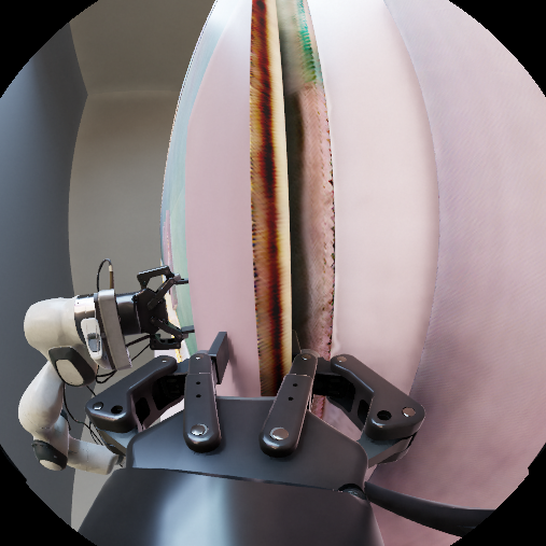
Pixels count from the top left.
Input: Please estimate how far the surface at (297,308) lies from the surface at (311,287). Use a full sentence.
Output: The straight-line distance between the surface at (297,308) and the surface at (311,287) is 19mm.
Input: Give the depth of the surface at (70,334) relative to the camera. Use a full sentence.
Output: From the viewpoint of this photo, the surface at (70,334) is 247mm away.
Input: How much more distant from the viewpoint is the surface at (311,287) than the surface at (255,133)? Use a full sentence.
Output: With the surface at (255,133) set to zero depth, the surface at (311,287) sits at 72mm.
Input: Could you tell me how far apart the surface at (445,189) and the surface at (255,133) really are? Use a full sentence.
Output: Between the surface at (445,189) and the surface at (255,133), the distance is 86mm.
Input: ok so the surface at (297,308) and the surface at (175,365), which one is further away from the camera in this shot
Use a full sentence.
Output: Of the surface at (297,308) and the surface at (175,365), the more remote from the camera is the surface at (297,308).
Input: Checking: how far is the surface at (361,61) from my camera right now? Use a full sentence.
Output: Relative to the camera, the surface at (361,61) sits at a depth of 98mm.
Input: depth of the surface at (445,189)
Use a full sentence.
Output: The depth of the surface at (445,189) is 67mm.
